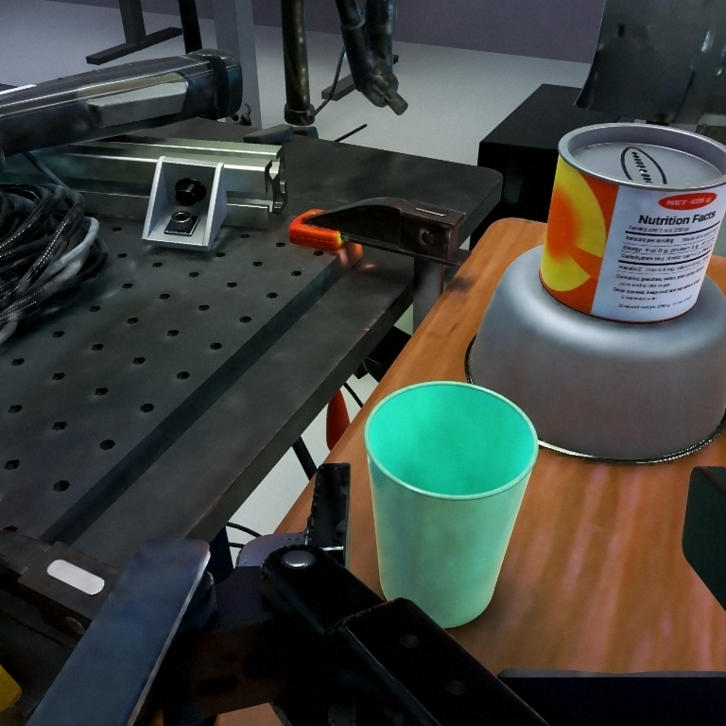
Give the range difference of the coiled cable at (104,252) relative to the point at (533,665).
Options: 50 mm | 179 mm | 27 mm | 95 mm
179 mm
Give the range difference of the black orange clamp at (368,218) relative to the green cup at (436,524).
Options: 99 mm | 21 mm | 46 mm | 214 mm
214 mm
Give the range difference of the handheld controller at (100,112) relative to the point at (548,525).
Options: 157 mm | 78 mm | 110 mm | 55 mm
157 mm
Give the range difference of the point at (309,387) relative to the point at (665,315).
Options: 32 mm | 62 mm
62 mm
